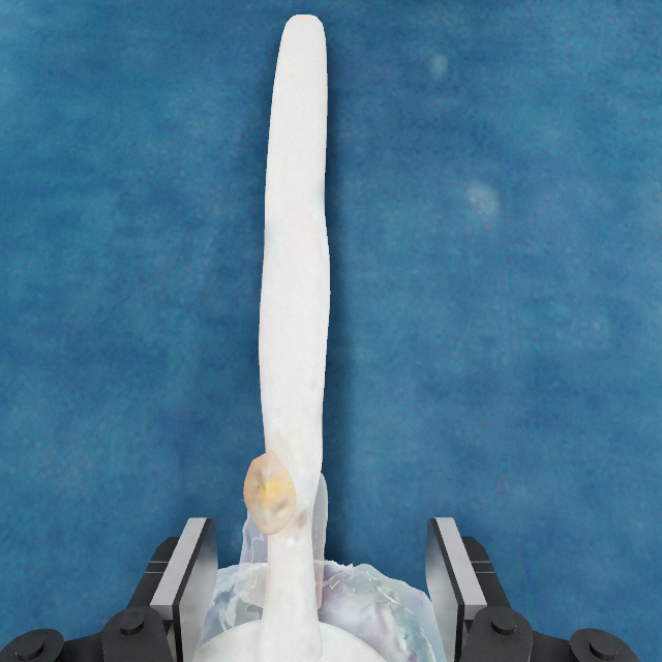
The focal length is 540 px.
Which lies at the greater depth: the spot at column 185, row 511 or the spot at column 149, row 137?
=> the spot at column 149, row 137
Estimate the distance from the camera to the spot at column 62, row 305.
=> 213 millimetres
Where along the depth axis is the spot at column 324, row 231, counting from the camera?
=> 188 millimetres
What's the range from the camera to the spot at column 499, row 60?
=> 243 millimetres
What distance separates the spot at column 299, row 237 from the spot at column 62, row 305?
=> 101 millimetres
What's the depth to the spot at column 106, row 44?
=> 241 millimetres
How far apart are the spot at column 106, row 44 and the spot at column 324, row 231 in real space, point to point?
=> 145 millimetres
